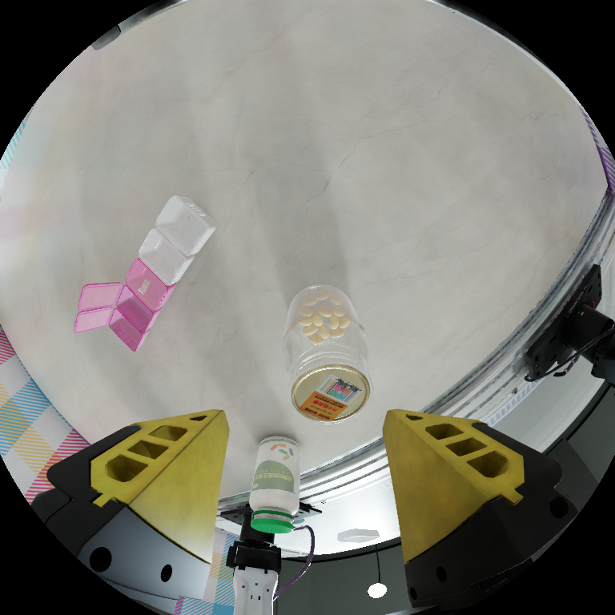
Give the depth of the white pill bottle at (x=279, y=507) relative to the camera. (in centimetres) Digits only.
Answer:
15.9
I'm wondering how far the white pill bottle at (x=279, y=507) is from the shallow tub at (x=363, y=533). (in centimetres) Digits only.
Answer:
46.5
Estimate depth: the shallow tub at (x=363, y=533). (in centimetres) Digits only.
Answer:
37.6
How far from the camera would you say the spot at (x=396, y=105) is (centimetres)? Digits only.
Answer:
12.4
How far is the spot at (x=540, y=339) away from the spot at (x=522, y=368) (centimetres)? Digits only.
Answer:
5.2
What is the depth separation between the spot at (x=283, y=215) and the spot at (x=222, y=372), the farther of the two (centimetres)? Digits only.
Answer:
4.9
what depth is the spot at (x=69, y=223) at
(in centimetres) Digits only.
Answer:
14.9
The spot at (x=283, y=215) and the spot at (x=69, y=223): distance (centimetres)? Digits only.
Answer:
24.4
